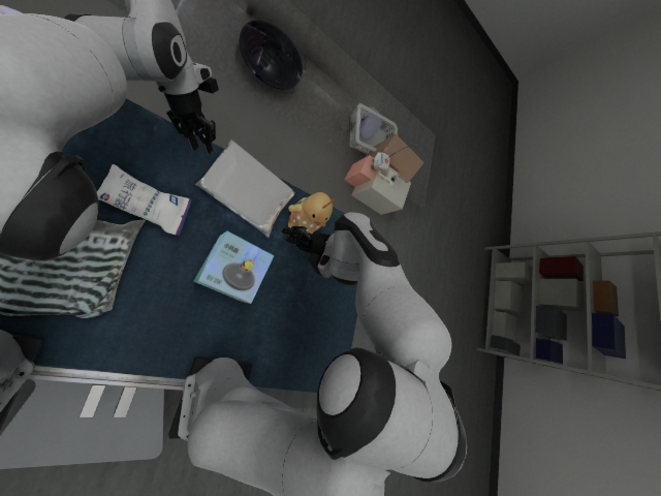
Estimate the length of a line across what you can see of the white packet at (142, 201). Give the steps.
True size: about 8.7 cm
Opposite edges: (137, 215), (150, 186)
Size in pixels = sqrt((150 - 137)^2 + (215 - 186)^2) = 32 px
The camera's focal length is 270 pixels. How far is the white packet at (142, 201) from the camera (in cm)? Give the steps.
Depth = focal length * true size / size in pixels = 270 * 8.7 / 32 = 73.4 cm
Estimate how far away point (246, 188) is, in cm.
89.8
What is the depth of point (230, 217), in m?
0.888
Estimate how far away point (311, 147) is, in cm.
199.9
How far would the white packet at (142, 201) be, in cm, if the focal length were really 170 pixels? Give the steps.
Depth = focal length * true size / size in pixels = 170 * 8.7 / 32 = 46.2 cm
